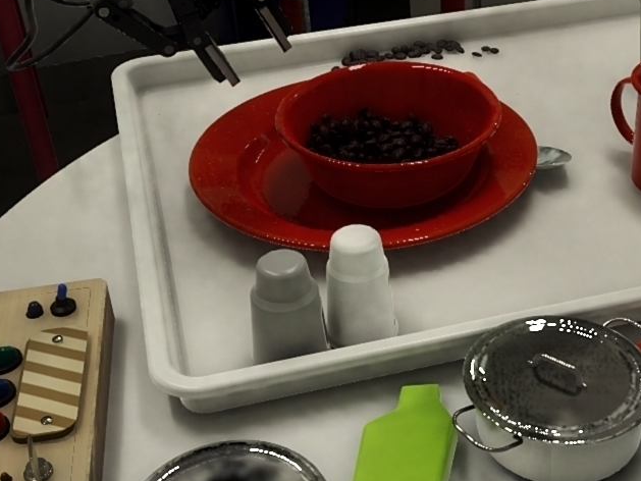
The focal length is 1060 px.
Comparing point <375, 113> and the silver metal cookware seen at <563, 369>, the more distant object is point <375, 113>.
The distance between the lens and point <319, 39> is ninety-six centimetres.
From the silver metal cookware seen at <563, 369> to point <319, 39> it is forty-nine centimetres.
